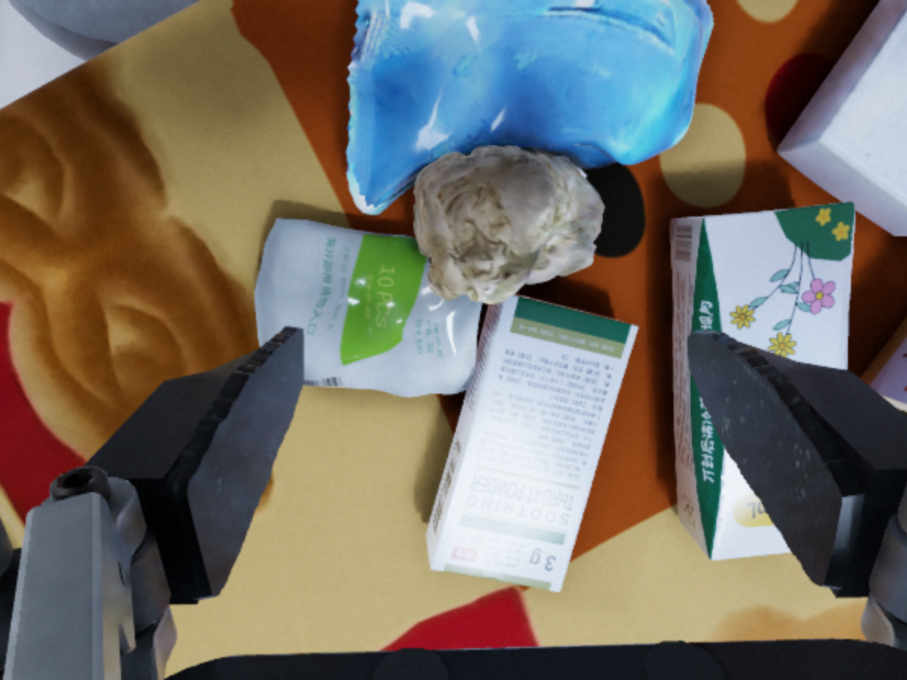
(1) How much should the hand move in the plane normal to the approach direction to point right at the crumpled brown paper near (x=483, y=221)? Use a full sentence.
Solution: The lateral and vertical move bringing the gripper in line with the crumpled brown paper near (x=483, y=221) is 1 mm left and 9 mm up.
(2) you're the gripper. is pixel (x=735, y=123) less than 300 mm from your fingertips?
Solution: yes
(3) Compute the distance between the fingertips and pixel (x=267, y=290). Use a full sentence.
Solution: From the end effector fingertips to pixel (x=267, y=290) it is 127 mm.
